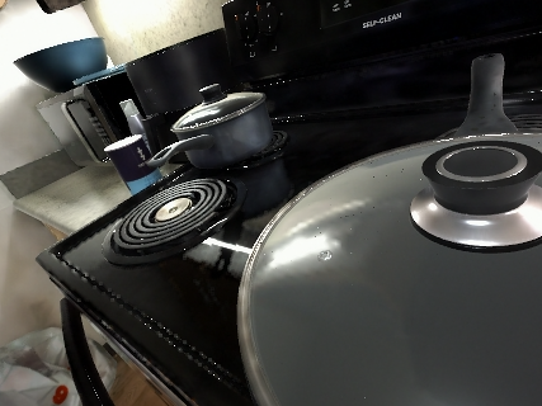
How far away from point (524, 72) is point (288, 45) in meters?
0.414

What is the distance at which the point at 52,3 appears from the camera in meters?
0.121

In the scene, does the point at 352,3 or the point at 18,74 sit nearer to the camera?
the point at 352,3

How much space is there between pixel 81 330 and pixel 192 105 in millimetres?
532

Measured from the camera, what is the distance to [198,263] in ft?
1.137

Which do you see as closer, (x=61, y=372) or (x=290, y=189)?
(x=290, y=189)

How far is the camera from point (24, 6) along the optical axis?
3.564 feet

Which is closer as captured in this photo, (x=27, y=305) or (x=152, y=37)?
(x=152, y=37)

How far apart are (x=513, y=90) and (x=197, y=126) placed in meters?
0.506

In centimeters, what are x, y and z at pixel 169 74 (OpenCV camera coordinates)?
(-24.1, -30.6, 70.6)

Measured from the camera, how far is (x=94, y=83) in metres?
0.834

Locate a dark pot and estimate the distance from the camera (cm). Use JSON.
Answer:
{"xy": [215, 144], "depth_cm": 52.2}

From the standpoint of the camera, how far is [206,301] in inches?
11.38

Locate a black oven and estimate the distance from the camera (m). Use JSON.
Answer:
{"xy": [71, 315], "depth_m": 0.451}

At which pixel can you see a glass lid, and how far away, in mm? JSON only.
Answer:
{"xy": [204, 116], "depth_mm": 517}

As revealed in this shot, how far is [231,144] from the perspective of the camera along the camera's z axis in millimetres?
525

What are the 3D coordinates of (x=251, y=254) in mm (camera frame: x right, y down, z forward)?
(-13, 35, 200)

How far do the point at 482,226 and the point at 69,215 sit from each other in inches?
36.03

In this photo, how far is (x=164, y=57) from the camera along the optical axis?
0.689 meters

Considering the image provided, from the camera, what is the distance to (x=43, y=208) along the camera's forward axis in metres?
0.914
